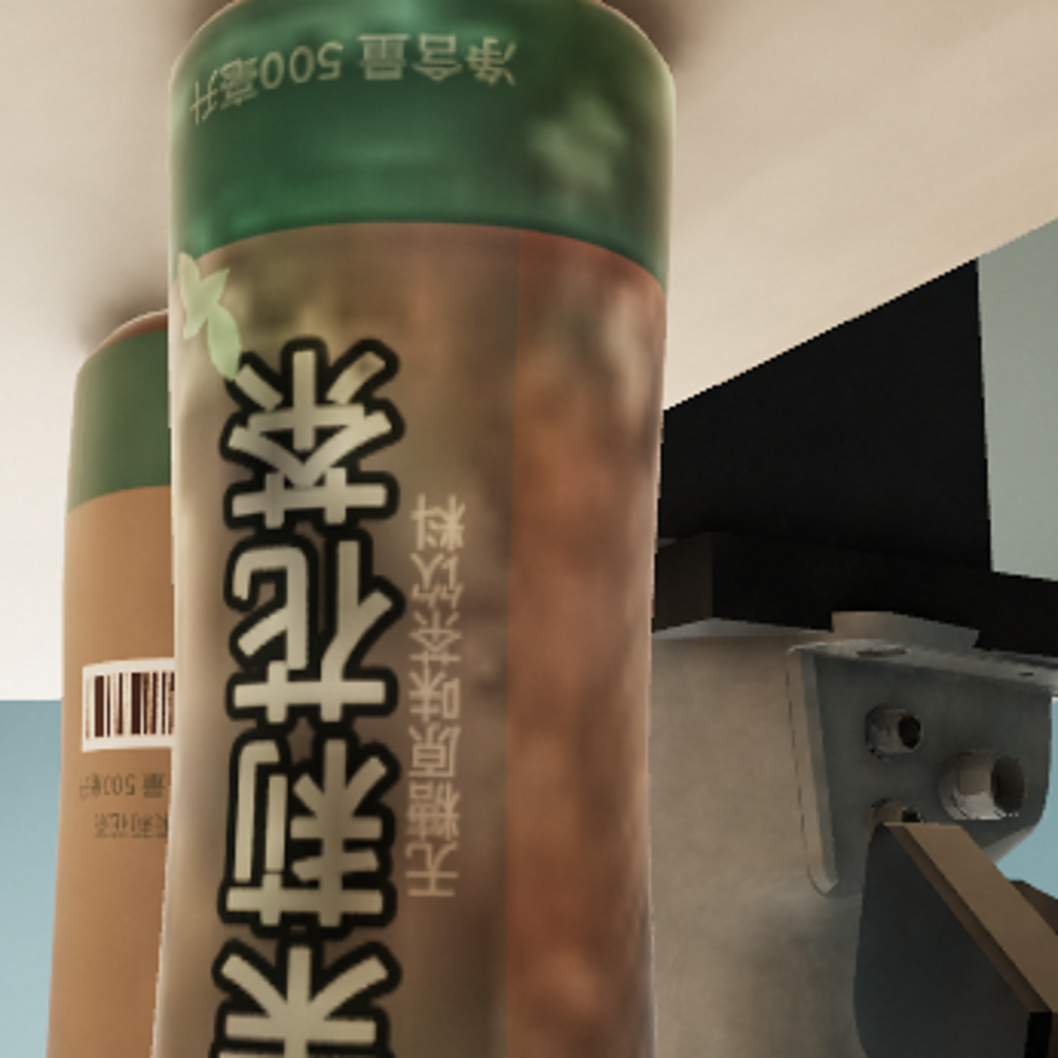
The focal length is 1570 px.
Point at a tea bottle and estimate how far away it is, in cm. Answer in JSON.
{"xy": [392, 212], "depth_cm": 17.1}
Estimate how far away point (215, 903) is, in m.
0.167
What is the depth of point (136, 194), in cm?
24.6
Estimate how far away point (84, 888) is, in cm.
27.9
